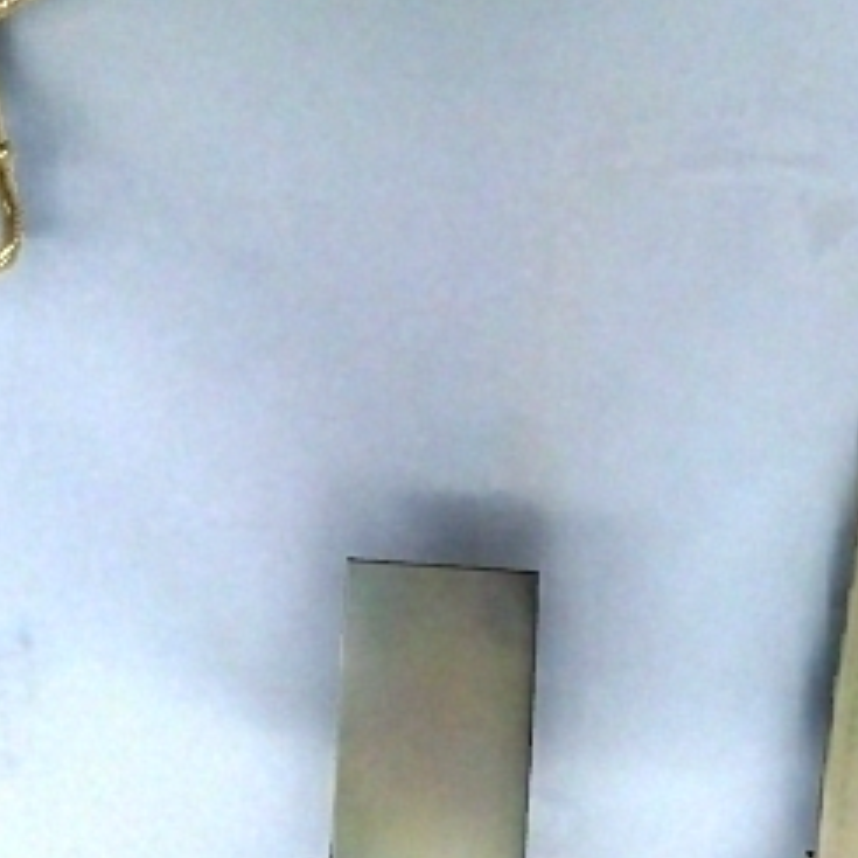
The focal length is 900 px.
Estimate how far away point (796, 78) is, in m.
0.159
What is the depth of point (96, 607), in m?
0.182
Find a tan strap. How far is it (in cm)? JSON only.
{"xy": [464, 632], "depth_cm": 15.8}
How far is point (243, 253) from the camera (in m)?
0.169
